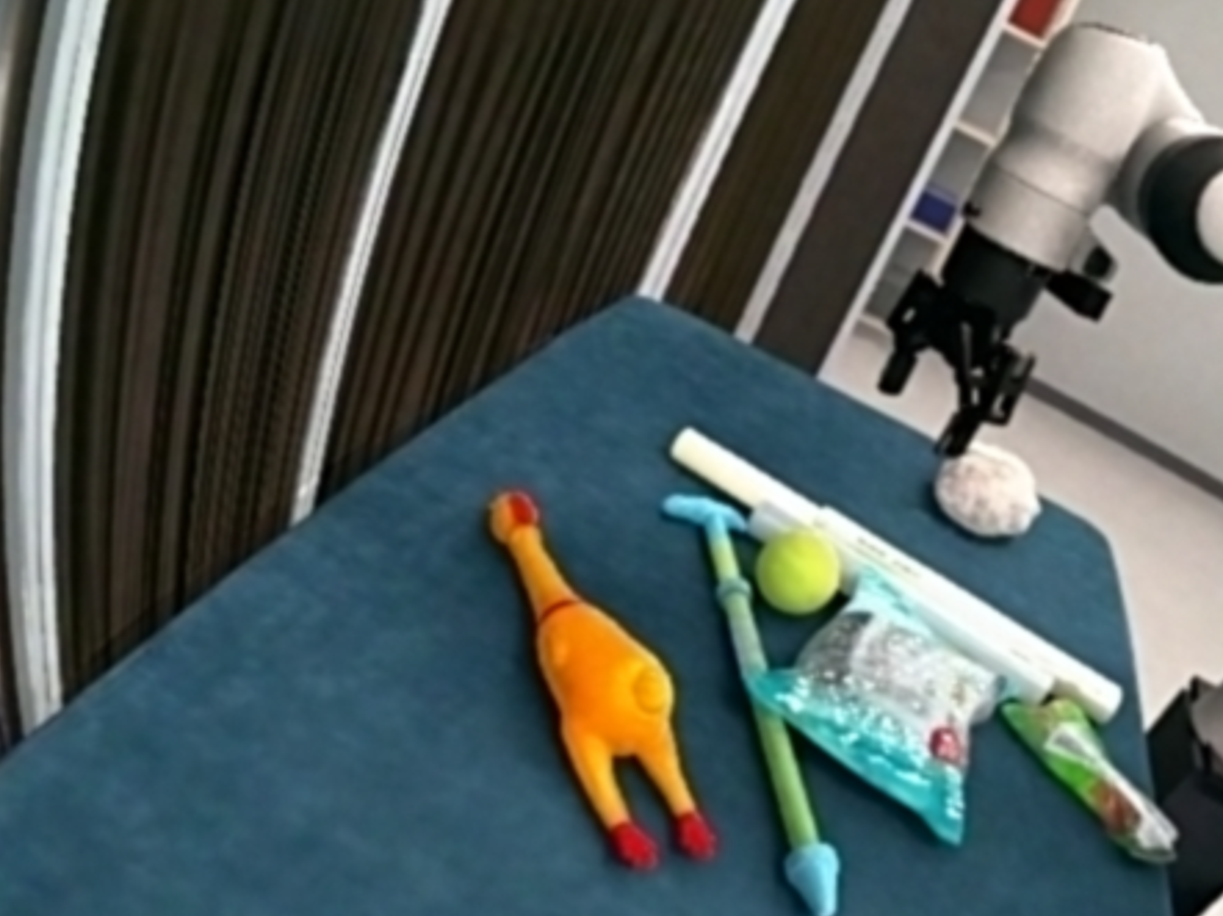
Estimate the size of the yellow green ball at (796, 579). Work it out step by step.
True size ≈ 6.6 cm
Endpoints: (796, 532), (796, 614)
Size in pixels = 614 - 532 = 82 px
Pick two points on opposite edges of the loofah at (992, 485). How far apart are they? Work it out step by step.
True size ≈ 9.5 cm
Endpoints: (965, 526), (1012, 456)
Size in pixels = sqrt((1012 - 965)^2 + (526 - 456)^2) = 84 px
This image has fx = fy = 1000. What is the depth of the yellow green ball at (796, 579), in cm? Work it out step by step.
Depth = focal length * true size / size in pixels = 1000 * 6.6 / 82 = 80.5 cm
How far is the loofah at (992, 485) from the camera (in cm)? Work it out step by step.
Depth = focal length * true size / size in pixels = 1000 * 9.5 / 84 = 113.1 cm
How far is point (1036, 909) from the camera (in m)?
0.638
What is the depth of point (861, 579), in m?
0.823
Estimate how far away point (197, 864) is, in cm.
41.8
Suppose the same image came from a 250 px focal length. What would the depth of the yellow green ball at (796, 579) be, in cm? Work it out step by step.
Depth = focal length * true size / size in pixels = 250 * 6.6 / 82 = 20.1 cm
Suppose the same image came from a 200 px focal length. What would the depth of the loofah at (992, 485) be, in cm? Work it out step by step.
Depth = focal length * true size / size in pixels = 200 * 9.5 / 84 = 22.6 cm
